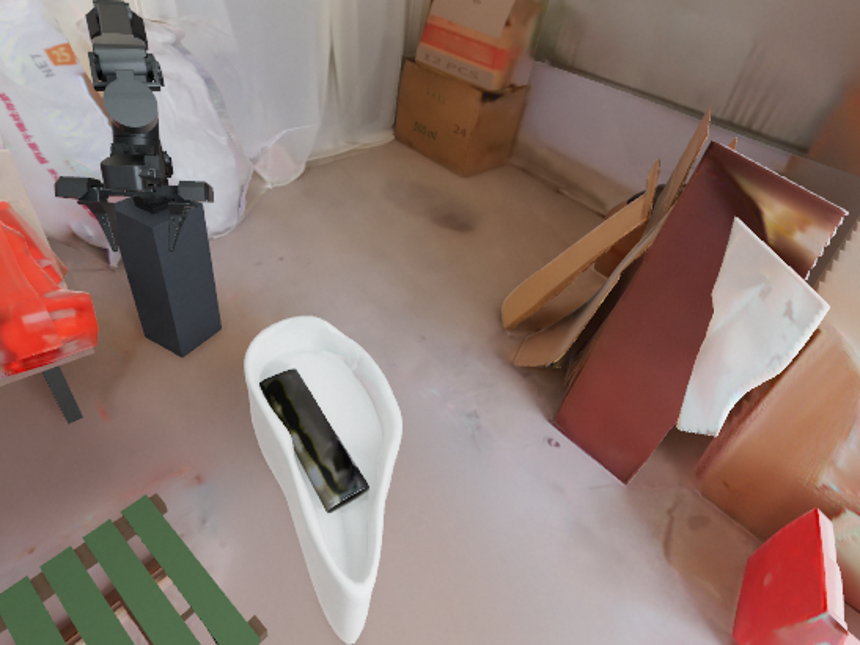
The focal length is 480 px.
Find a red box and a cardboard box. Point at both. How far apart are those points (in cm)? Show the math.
Red box: at (797, 615), depth ≈ 83.3 cm
Cardboard box: at (488, 43), depth ≈ 208.8 cm
Difference in the image plane ≈ 167.4 cm
Depth difference = 208.8 - 83.3 = 125.5 cm
Straight-line distance = sqrt(difference in the image plane^2 + depth difference^2) = sqrt(167.4^2 + 125.5^2) = 209.2 cm
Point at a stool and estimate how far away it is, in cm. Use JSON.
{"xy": [170, 631], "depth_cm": 59.4}
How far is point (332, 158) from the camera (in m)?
2.344
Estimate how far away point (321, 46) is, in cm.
210.6
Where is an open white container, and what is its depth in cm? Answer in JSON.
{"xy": [374, 409], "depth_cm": 104.9}
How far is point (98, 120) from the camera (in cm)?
143.7
